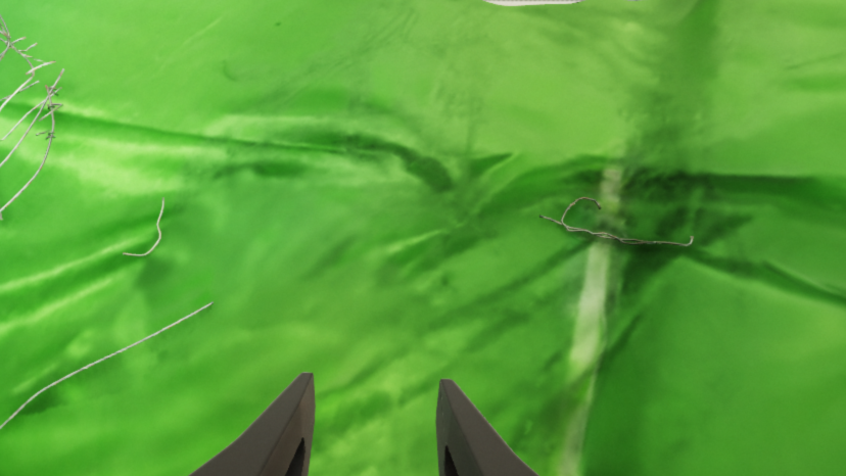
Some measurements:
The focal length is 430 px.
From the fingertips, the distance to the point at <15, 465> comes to 8.9 in.
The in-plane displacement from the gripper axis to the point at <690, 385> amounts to 6.0 in right and 2.9 in down.
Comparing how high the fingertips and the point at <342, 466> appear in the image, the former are higher.
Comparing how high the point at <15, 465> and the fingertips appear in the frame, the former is lower.
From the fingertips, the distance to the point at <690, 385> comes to 7.5 in.
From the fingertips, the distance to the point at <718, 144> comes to 11.0 in.
